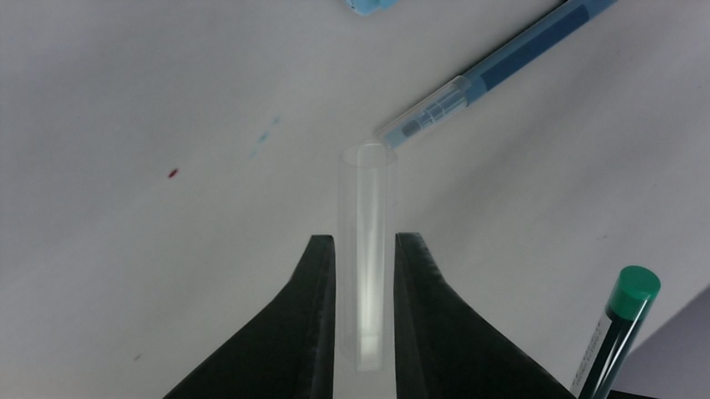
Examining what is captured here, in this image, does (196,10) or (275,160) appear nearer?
(196,10)

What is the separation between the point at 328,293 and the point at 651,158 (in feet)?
1.238

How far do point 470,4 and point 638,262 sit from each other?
375 mm

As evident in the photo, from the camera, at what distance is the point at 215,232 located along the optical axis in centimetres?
26.3

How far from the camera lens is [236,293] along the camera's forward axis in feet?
0.958

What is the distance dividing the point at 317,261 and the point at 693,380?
759mm

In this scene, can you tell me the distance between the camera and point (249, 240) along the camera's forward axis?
277mm

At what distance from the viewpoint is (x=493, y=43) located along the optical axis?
295 millimetres

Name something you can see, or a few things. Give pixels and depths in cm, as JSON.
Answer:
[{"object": "blue pen", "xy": [534, 39], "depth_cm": 29.4}, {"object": "green pen", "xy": [633, 312], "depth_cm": 20.9}]

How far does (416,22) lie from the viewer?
26.0cm

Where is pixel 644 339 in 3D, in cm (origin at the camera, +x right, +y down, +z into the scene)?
(28.1, 13.6, 74.9)

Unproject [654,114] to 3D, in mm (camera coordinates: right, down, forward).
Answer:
(167, -47, 431)

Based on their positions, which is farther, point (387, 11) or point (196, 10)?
point (387, 11)

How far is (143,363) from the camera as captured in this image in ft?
0.930

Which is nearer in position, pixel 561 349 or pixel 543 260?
pixel 543 260

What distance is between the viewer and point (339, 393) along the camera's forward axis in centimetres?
40.2

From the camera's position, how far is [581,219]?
45.9 centimetres

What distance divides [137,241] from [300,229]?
6.9cm
